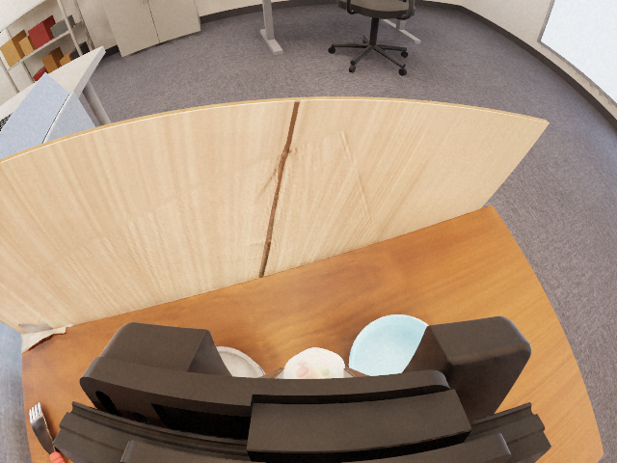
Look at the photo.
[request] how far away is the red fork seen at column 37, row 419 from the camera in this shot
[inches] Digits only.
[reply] 6.3
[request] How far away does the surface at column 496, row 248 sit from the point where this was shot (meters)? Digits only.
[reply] 0.271
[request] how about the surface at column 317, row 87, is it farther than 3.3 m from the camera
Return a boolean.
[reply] False
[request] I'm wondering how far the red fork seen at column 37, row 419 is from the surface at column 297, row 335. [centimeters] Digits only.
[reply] 30.1
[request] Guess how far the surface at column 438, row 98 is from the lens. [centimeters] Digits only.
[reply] 164.4
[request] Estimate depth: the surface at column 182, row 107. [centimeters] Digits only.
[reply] 163.5
